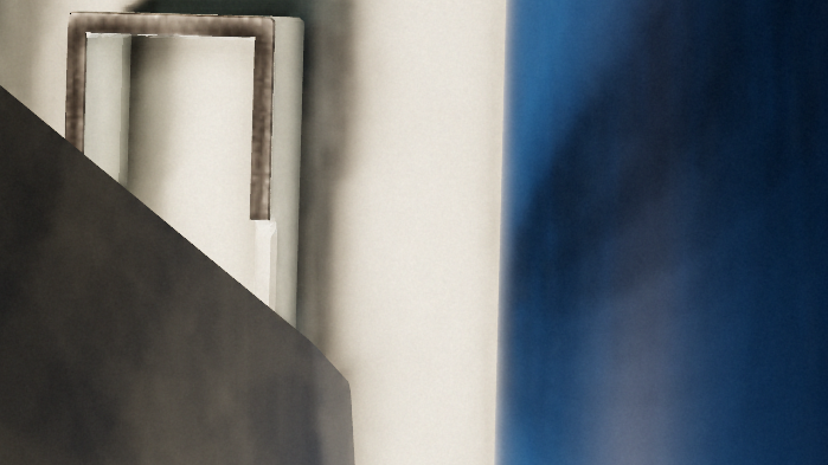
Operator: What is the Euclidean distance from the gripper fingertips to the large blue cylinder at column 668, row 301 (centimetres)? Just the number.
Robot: 1.1
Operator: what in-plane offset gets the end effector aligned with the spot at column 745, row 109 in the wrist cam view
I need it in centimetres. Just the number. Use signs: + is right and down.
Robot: (+0.6, -1.9)
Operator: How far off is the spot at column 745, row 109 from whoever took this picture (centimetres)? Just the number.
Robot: 11.9
